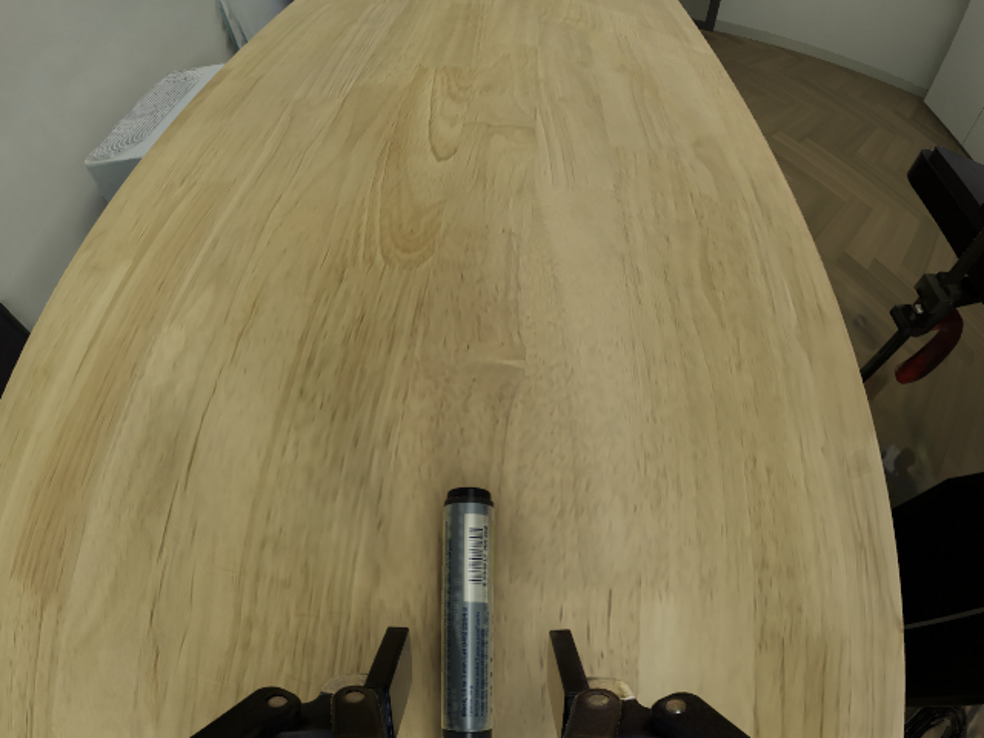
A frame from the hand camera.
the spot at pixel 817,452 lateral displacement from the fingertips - 16.0 centimetres right
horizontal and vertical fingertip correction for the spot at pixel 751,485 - 11.8 centimetres right and 4.2 centimetres up
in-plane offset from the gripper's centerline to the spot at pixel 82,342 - 24.2 centimetres left and 10.9 centimetres up
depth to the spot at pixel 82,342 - 23.4 centimetres
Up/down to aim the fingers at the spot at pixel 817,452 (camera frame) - up
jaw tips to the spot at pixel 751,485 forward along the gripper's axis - 4.9 centimetres
